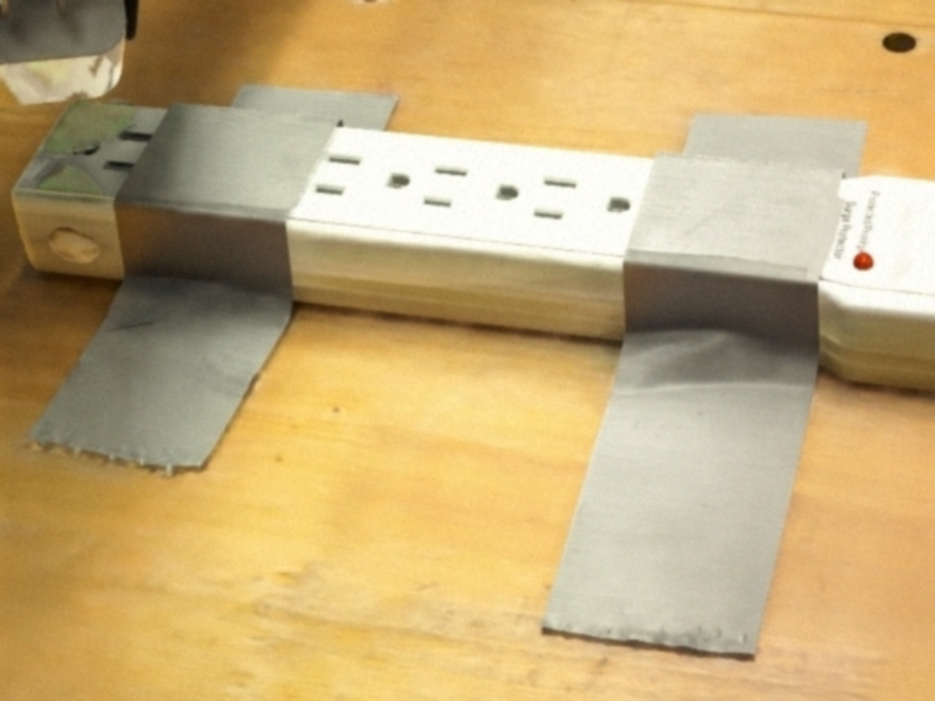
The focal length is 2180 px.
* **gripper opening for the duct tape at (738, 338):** 5 cm.
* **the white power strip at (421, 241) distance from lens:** 54 cm.
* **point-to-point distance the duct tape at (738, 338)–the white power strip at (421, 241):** 8 cm.
